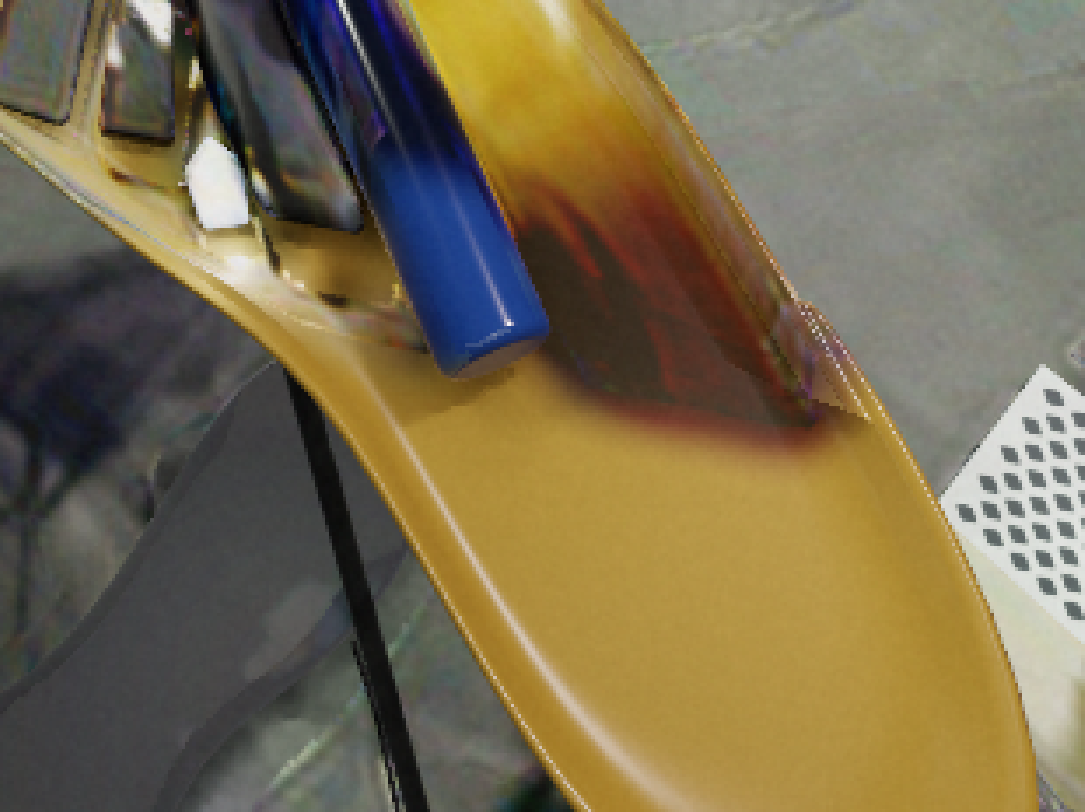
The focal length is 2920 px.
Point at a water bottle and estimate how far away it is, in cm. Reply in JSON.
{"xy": [456, 285], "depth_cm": 213.4}
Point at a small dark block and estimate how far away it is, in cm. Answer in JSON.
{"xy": [138, 71], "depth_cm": 225.5}
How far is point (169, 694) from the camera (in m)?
2.76
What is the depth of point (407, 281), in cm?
216.2
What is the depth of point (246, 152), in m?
2.21
